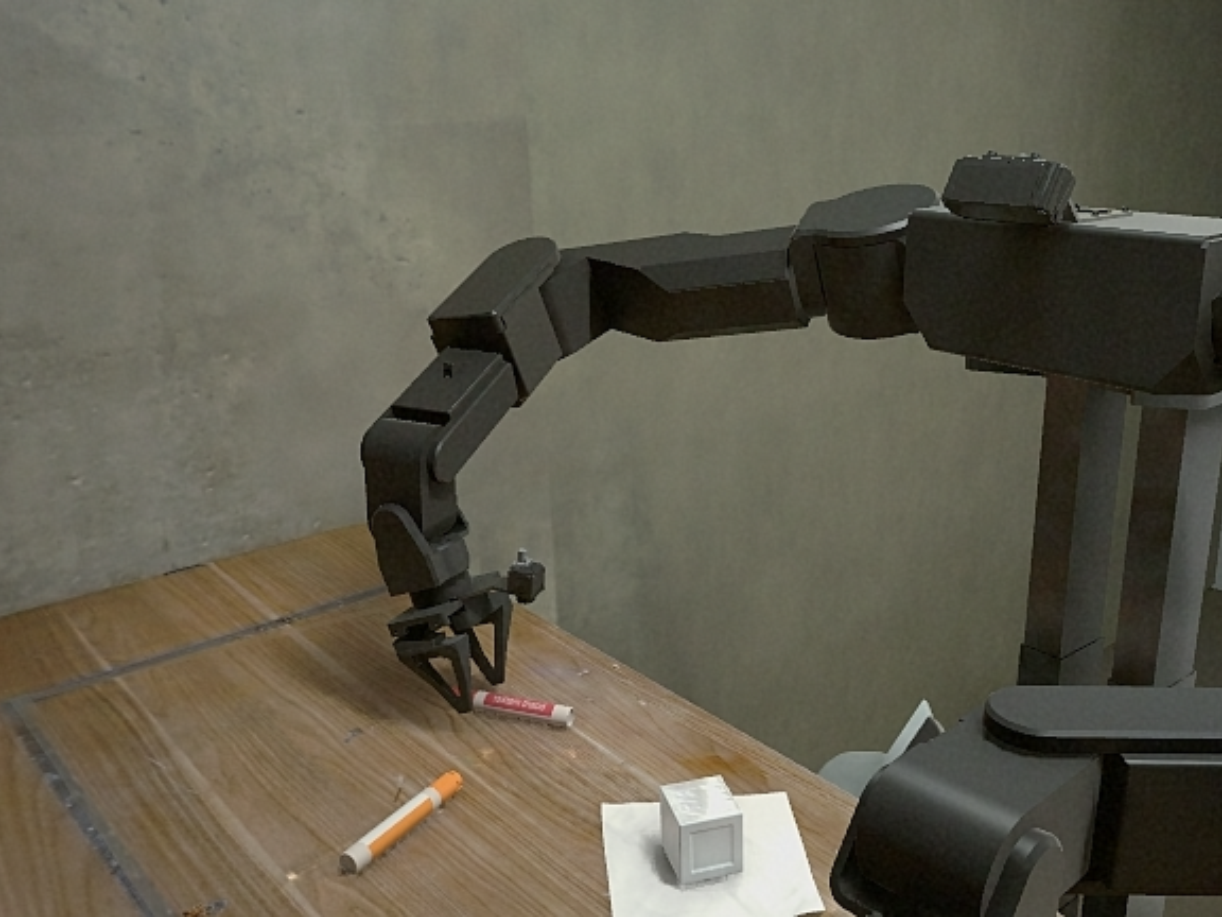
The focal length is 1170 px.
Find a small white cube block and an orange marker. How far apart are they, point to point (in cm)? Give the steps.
Small white cube block: pixel (707, 826), depth ~ 83.4 cm
Orange marker: pixel (351, 854), depth ~ 85.7 cm
Gap in the image plane ~ 26.2 cm
Depth gap = 85.7 - 83.4 = 2.3 cm
Distance = sqrt(gap in the image plane**2 + depth gap**2) = sqrt(26.2**2 + 2.3**2) = 26.3 cm
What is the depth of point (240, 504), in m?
1.45
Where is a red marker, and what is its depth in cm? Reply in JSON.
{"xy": [561, 718], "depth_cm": 104.8}
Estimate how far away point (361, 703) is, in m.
1.10
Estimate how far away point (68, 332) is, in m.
1.28
